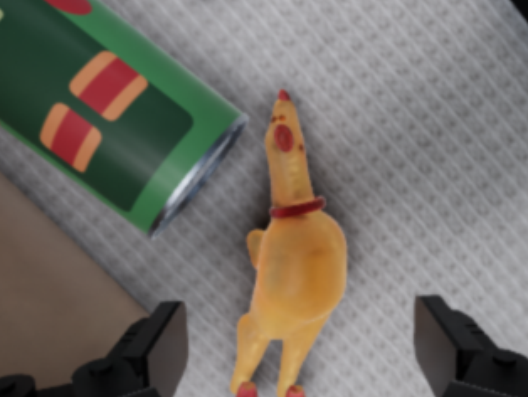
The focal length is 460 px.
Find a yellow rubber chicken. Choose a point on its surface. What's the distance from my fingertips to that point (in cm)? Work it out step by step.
Where the fingertips would meet: pixel (300, 325), depth ≈ 14.8 cm
Yellow rubber chicken: pixel (313, 239), depth ≈ 20.2 cm
Ahead = object depth - fingertip depth = 20.2 - 14.8 = 5.4 cm
Right of the fingertips ≈ 0.7 cm
Down from the fingertips ≈ -2.1 cm
Total distance = √(ahead² + right² + down²) = √(5.4² + 0.7² + (-2.1)²) = 5.8 cm
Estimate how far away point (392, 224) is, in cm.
23.5
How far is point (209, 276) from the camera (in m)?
0.239
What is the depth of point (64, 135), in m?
0.164
